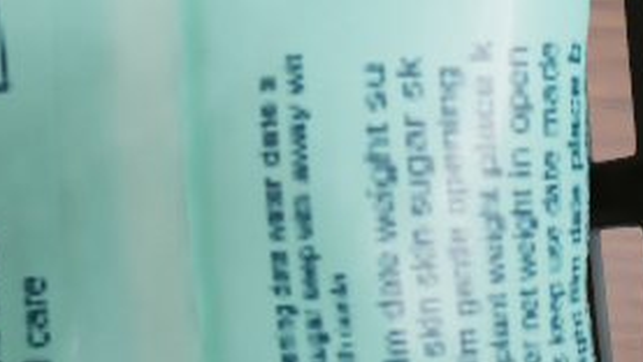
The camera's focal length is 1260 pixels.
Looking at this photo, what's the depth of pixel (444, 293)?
2.8 inches
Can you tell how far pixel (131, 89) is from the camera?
2.8 inches
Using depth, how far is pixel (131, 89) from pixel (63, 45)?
0.2 inches
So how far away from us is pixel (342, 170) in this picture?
2.8 inches
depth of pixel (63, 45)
2.8 inches
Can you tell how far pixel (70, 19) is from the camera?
2.8 inches
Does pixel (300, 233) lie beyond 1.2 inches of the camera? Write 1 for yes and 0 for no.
1
